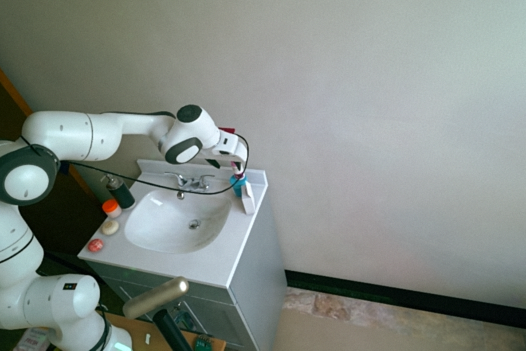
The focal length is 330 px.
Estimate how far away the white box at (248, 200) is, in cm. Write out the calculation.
True size: about 11.2 cm
Endpoints: (244, 185), (252, 213)
Size in the image = sqrt((252 - 244)^2 + (213 - 185)^2) = 29 px
Distance = focal length * true size / size in the image = 330 * 11.2 / 29 = 127.4 cm
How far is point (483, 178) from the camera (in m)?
1.095
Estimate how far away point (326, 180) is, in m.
1.290
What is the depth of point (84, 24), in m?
1.076
